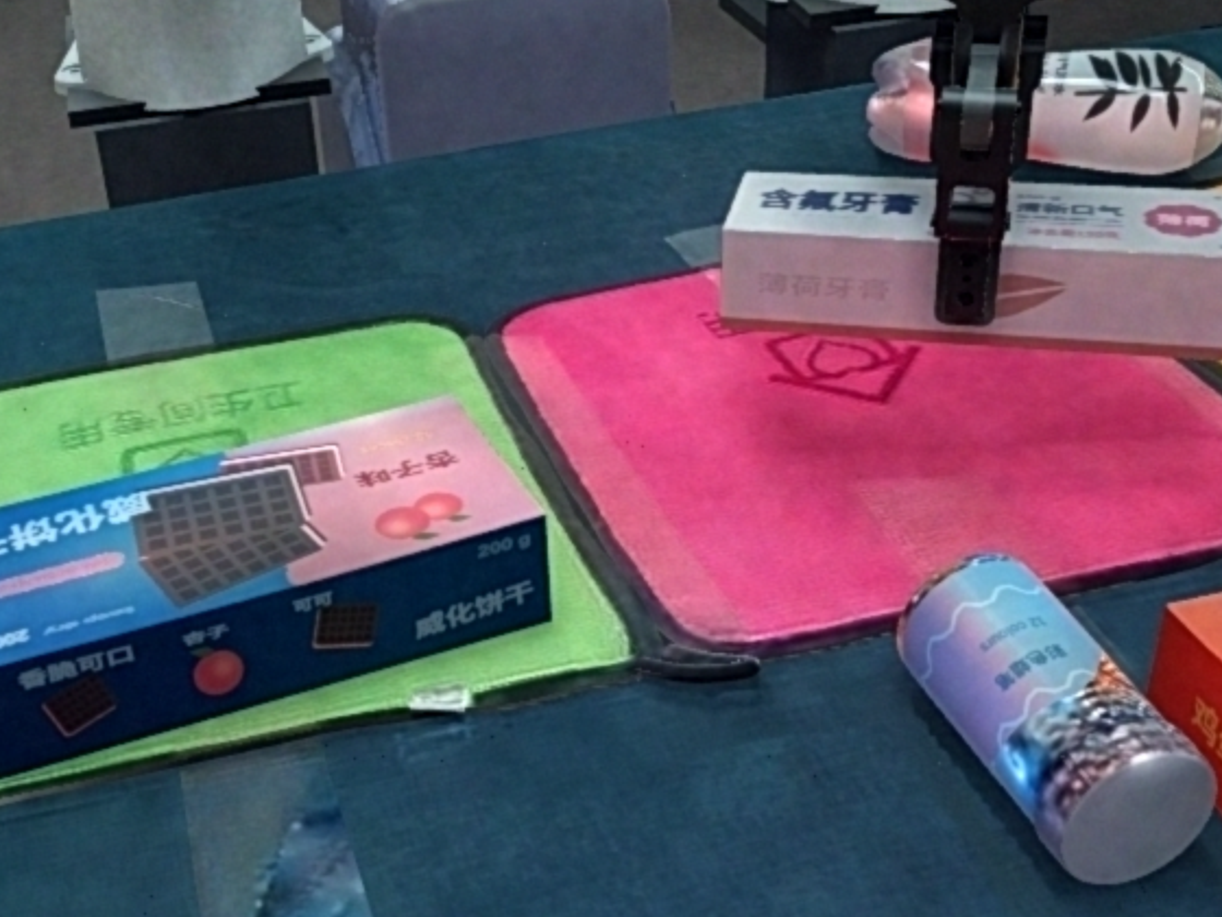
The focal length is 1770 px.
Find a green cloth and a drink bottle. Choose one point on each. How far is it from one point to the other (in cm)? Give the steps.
Green cloth: at (243, 835), depth: about 58.5 cm
Drink bottle: at (1155, 132), depth: about 93.5 cm
Difference across the image: about 53.2 cm
Depth difference = 93.5 - 58.5 = 35.0 cm
Straight-line distance = sqrt(difference across the image^2 + depth difference^2) = sqrt(53.2^2 + 35.0^2) = 63.7 cm
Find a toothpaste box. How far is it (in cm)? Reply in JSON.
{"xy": [1183, 249], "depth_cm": 63.6}
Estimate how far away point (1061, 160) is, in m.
0.971
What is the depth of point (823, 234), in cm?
67.0
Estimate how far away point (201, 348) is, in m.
0.863
